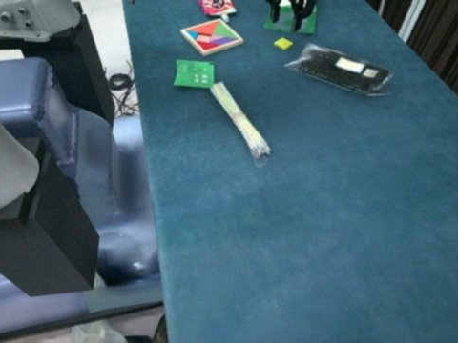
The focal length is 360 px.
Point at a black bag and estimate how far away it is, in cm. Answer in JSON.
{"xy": [343, 76], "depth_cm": 79.6}
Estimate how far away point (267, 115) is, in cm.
74.3
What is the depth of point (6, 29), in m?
0.843
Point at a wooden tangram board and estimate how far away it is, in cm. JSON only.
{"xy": [220, 47], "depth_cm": 87.4}
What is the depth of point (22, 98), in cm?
70.2
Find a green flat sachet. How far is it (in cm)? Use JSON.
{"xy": [196, 73], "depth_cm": 80.7}
